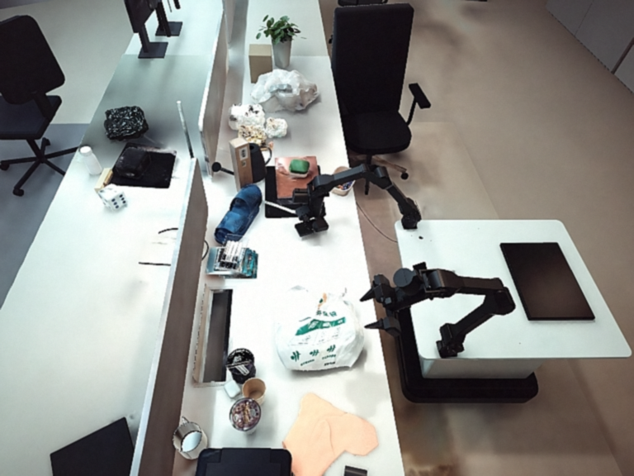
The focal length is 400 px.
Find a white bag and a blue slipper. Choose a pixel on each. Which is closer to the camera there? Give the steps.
White bag: pixel (300, 94), depth ≈ 236.2 cm
Blue slipper: pixel (234, 223), depth ≈ 176.2 cm
Comparison: 176.2 < 236.2
Closer to the camera: blue slipper
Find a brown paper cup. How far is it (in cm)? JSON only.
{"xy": [255, 387], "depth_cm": 134.8}
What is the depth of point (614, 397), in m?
2.168
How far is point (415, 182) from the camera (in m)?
3.184
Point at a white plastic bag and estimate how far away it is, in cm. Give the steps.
Pixel: (309, 330)
Edges: (274, 330), (359, 322)
Span in the image = √((359 - 274)² + (330 - 322)²) = 85 px
True span ≈ 30.2 cm
Distance from the camera = focal length · true span / span in the image = 400 · 30.2 / 85 = 142.1 cm
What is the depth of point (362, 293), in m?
1.633
